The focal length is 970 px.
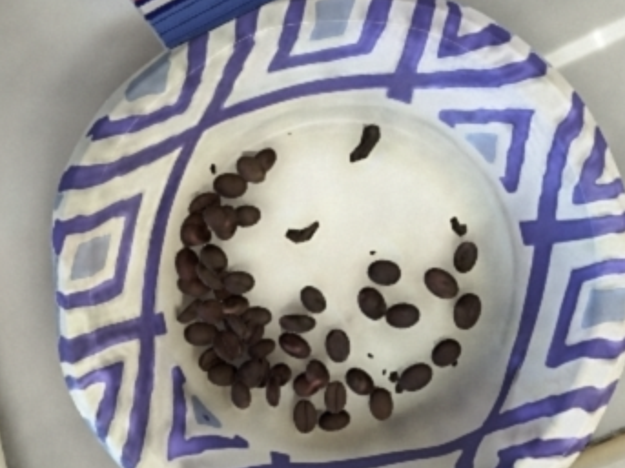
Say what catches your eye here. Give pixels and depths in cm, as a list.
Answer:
- bowl (390, 95): 27.7 cm

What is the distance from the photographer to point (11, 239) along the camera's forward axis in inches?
11.23

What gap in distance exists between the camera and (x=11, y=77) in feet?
0.936

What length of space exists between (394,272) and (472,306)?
0.025 m

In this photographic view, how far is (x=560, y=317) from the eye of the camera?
0.862 feet

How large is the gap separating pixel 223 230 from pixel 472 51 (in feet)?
0.277

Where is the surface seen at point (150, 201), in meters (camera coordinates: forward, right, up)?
(0.269, -0.045, 0.009)

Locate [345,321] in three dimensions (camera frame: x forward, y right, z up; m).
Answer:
(0.285, 0.010, -0.026)

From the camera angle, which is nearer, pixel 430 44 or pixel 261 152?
pixel 430 44

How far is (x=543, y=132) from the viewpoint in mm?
253

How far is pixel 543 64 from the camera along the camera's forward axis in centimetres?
25.1

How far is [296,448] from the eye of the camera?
0.912 feet

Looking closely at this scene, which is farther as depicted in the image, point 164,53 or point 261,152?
point 261,152

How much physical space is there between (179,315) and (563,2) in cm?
14.3

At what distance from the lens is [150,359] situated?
0.876ft

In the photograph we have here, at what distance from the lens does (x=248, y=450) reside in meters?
0.271
